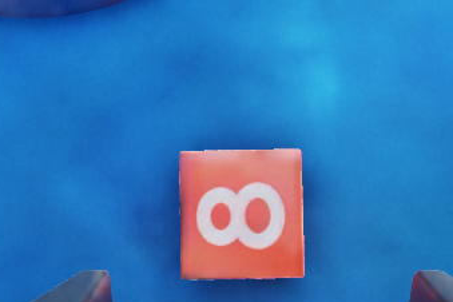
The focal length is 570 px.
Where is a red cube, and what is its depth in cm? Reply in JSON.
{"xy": [257, 218], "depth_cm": 13.3}
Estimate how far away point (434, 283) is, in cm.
8.6
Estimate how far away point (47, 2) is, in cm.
16.0
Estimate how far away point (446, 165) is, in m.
0.165
